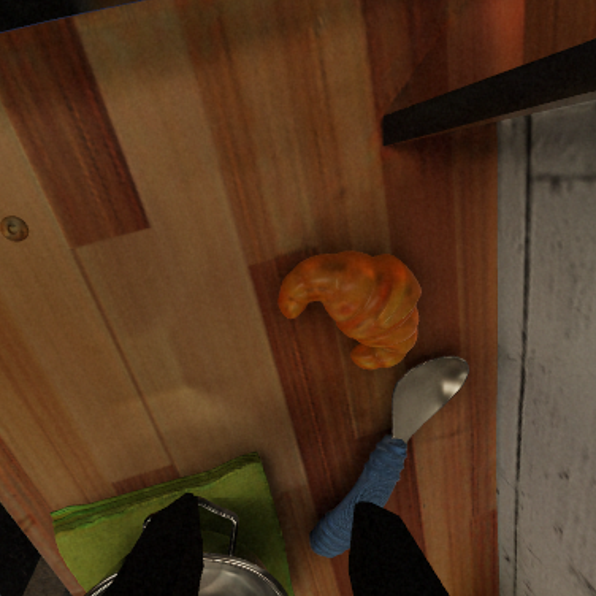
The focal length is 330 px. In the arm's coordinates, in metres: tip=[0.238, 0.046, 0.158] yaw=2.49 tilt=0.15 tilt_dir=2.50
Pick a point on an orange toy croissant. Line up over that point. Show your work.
Orange toy croissant: pixel (344, 289)
Spot straight below the gripper: (251, 386)
Gap right in the image ≈ 0.032 m
Gap up in the image ≈ 0.052 m
Image right, in the arm's axes = (cos(yaw), sin(yaw)) = (cos(2.49), sin(2.49)) = (-0.795, 0.606)
Image up, in the arm's axes = (-sin(yaw), cos(yaw)) = (-0.606, -0.795)
Move = gap right * image right + gap up * image up = 0.032 * (-0.795, 0.606) + 0.052 * (-0.606, -0.795) = (-0.057, -0.022) m
Goal = tip + move = (0.238, 0.046) + (-0.057, -0.022) = (0.181, 0.024) m
Distance to move = sqrt((-0.057)^2 + (-0.022)^2) = 0.061 m
Lined up already (within 0.02 m)? 0.061 >= 0.02, so no
